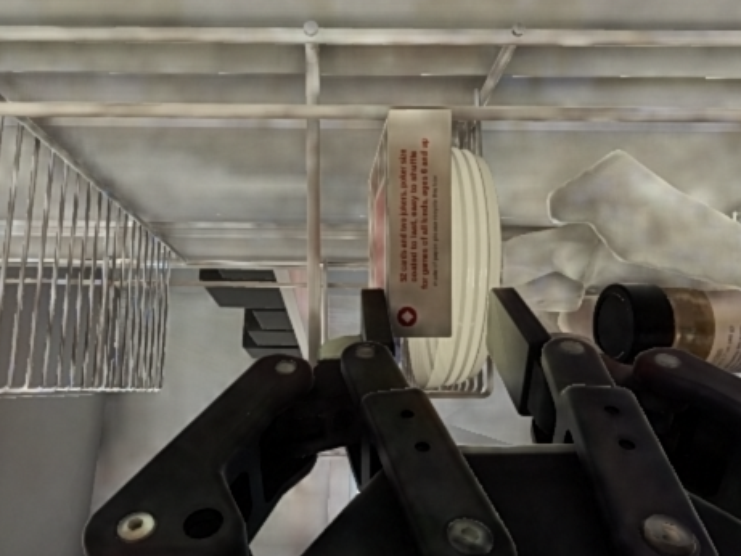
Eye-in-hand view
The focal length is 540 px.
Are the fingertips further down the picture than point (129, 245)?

Yes.

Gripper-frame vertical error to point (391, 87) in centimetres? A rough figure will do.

Relative to where the jaws point in the wrist view, point (391, 87) is 6 centimetres up.

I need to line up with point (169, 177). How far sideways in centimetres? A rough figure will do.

The side-to-side move that centers the gripper on point (169, 177) is 12 centimetres to the left.

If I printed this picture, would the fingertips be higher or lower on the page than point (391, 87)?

In the picture, the fingertips appear lower than point (391, 87).

